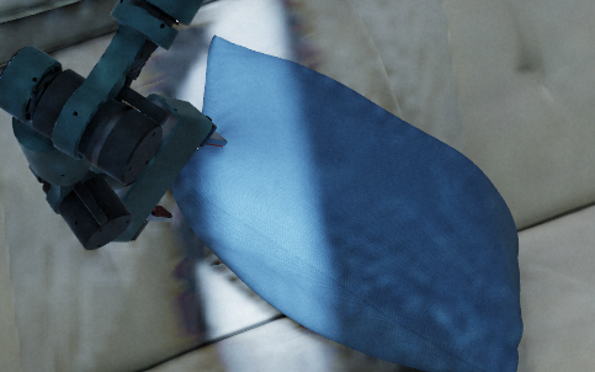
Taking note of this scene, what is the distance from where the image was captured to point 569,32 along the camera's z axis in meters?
4.162

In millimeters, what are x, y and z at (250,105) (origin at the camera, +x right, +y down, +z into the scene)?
(-50, -86, 3777)

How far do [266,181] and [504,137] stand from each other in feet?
1.820

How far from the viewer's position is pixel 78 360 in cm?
377.7

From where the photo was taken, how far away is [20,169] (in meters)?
3.779

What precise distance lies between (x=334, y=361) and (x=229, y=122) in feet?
0.908

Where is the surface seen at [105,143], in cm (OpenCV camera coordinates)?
(-16.1, -3.6, 295.6)

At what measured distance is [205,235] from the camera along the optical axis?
11.803ft

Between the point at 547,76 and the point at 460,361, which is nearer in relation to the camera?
the point at 460,361

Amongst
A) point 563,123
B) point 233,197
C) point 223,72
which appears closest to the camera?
point 233,197

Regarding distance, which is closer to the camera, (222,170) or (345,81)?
(222,170)

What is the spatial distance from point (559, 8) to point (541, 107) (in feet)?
0.420

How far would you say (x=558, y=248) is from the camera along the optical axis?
399.4cm

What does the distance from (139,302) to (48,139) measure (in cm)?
75.8

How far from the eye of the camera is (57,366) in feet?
12.347

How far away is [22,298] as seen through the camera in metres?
3.746

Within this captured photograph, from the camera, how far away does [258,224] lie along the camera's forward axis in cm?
359.0
